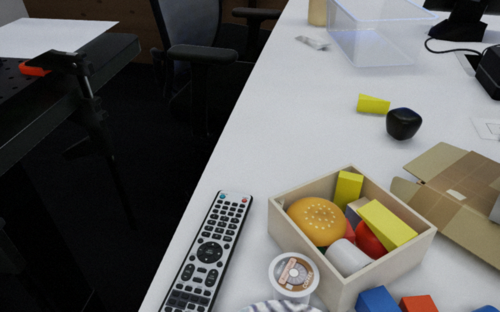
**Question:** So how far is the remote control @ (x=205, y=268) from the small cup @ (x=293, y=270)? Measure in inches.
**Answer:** 3.9 inches

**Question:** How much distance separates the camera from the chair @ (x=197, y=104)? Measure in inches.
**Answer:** 43.5 inches

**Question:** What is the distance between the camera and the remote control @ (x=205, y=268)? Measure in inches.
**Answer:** 14.8 inches

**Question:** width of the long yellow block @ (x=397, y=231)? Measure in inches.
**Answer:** 1.2 inches

